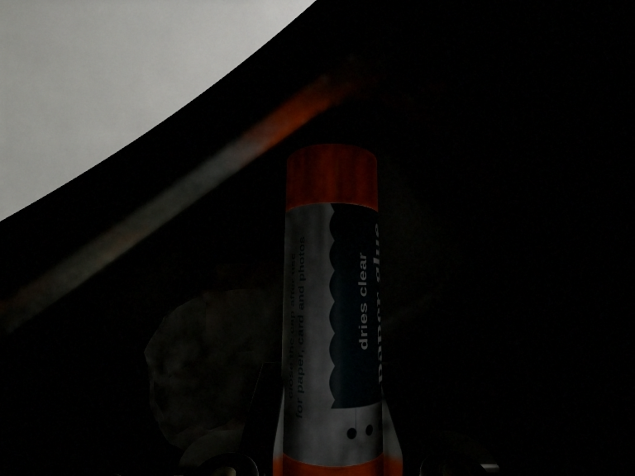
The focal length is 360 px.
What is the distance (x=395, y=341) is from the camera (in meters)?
0.17

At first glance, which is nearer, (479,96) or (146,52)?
(479,96)

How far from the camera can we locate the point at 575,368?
0.345 feet

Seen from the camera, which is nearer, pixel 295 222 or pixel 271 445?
pixel 271 445

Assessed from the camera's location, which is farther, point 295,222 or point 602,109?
point 295,222

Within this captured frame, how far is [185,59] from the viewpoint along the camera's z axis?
0.447 ft

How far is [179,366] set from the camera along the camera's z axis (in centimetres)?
10.5

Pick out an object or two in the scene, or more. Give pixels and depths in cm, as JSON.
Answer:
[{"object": "glue stick", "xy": [315, 432], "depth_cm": 8.4}]

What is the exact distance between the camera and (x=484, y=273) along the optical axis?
0.498 ft

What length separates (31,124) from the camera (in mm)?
142

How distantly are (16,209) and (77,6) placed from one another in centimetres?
8.4

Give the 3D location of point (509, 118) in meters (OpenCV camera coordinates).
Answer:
(0.038, -0.024, 0.072)

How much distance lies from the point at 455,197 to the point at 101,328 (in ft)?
0.53

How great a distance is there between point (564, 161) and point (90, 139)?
0.16m

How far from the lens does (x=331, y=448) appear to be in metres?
0.08

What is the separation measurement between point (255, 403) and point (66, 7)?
14.9 cm

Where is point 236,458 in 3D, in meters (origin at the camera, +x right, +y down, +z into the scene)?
(-0.015, 0.039, 0.065)

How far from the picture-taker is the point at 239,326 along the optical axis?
0.11 m
